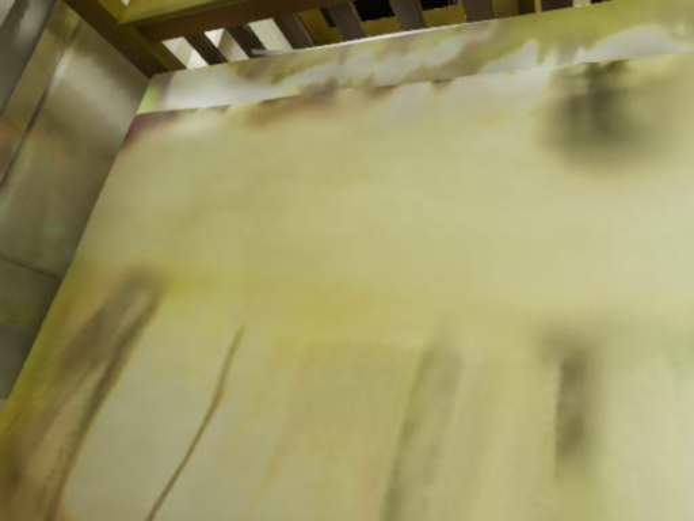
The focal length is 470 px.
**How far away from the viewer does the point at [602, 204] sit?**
459 millimetres

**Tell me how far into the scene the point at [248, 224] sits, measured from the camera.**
654 millimetres

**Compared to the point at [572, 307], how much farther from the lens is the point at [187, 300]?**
212 millimetres

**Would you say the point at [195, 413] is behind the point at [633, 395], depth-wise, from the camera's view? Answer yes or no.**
yes

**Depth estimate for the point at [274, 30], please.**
1411 millimetres

